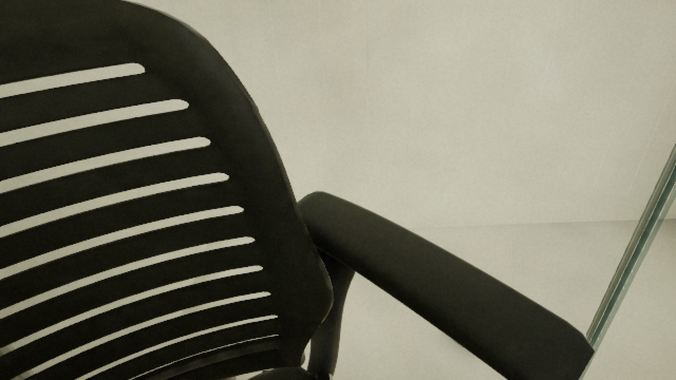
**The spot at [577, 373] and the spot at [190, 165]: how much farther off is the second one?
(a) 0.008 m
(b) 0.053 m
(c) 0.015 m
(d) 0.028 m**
b

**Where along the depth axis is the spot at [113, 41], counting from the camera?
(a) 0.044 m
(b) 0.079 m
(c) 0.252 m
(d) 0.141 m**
c

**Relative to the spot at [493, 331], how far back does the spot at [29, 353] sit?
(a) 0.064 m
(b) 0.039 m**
b

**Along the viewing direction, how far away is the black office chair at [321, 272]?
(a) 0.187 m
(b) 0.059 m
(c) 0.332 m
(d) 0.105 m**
c

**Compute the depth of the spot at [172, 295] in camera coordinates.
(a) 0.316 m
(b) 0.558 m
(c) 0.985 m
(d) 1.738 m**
a

